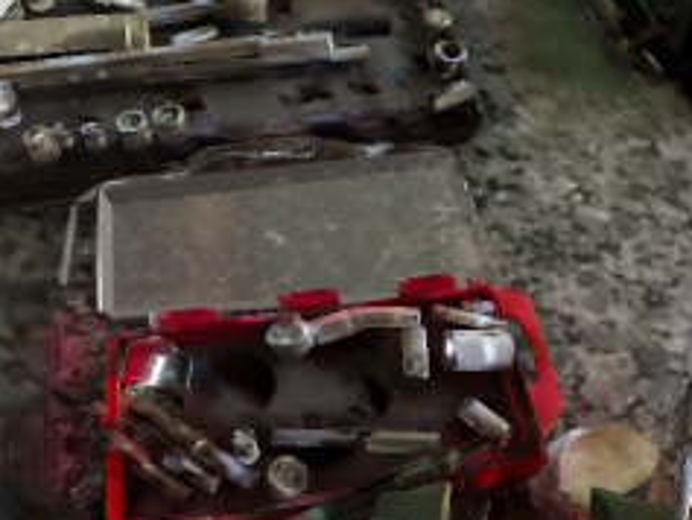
Of the spot at [229, 135] and the spot at [681, 366], which is a longer way from the camera?
The spot at [229, 135].
is the spot at [658, 241] nearer to camera compared to the spot at [489, 407]
(Y/N)
N
Find the distance between the spot at [433, 340] and the camera. (Unit: inches)
The camera is 16.1 inches from the spot at [433, 340].
What's the range from the camera to the spot at [675, 425] (inches)?
It's 15.6 inches away.
what is distance of the spot at [7, 97] to the camera
(Unit: inches)
18.3 inches or so.
